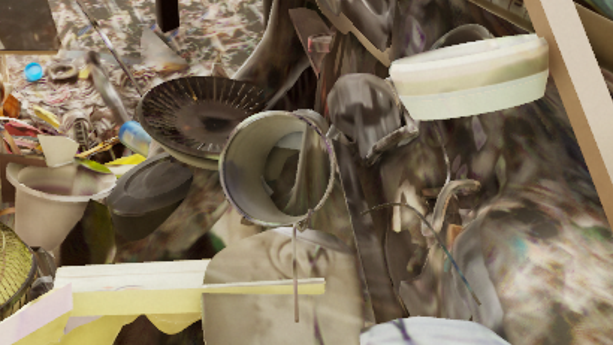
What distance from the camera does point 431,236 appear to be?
1.566 metres

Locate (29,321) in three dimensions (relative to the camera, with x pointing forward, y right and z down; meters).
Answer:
(1.477, -0.278, 0.150)

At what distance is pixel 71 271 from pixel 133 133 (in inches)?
25.08

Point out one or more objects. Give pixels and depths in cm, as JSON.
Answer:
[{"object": "dark slotted disc", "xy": [178, 106], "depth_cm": 188.5}, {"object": "metal cylinder", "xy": [275, 133], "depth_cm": 173.1}]

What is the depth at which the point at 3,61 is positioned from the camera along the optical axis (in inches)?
100.04

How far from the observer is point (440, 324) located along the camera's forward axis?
1490mm

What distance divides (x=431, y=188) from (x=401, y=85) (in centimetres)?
15.7

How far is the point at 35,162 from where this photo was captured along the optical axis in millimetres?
1972

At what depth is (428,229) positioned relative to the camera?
5.132 feet

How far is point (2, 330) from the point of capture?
4.850ft

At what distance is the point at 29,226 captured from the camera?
1924 mm

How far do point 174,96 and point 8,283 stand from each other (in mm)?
376

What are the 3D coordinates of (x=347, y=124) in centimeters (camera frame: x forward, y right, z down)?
(169.3, 4.6, -5.4)

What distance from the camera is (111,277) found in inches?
62.26
